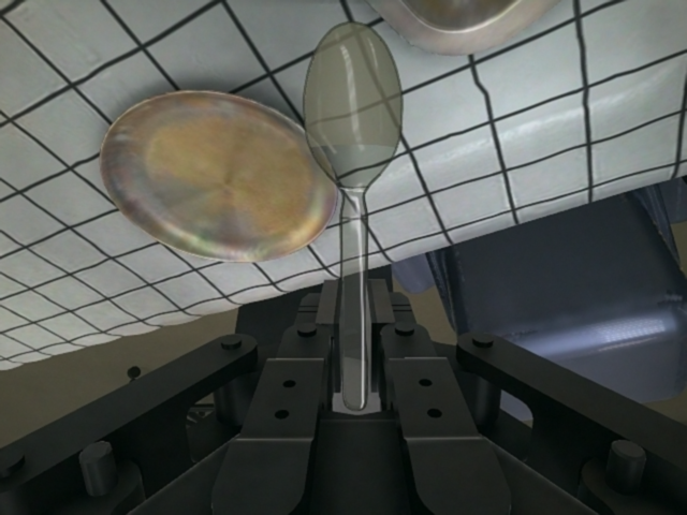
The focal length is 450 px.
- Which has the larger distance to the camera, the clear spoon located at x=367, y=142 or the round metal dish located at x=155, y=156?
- The round metal dish
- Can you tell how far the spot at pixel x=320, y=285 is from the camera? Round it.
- Approximately 19 in
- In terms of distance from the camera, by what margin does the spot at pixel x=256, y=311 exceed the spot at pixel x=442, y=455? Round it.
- Approximately 17 in
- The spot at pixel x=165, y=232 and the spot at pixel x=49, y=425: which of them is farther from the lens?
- The spot at pixel x=165, y=232
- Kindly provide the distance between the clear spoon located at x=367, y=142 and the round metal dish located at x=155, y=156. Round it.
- Approximately 7 in
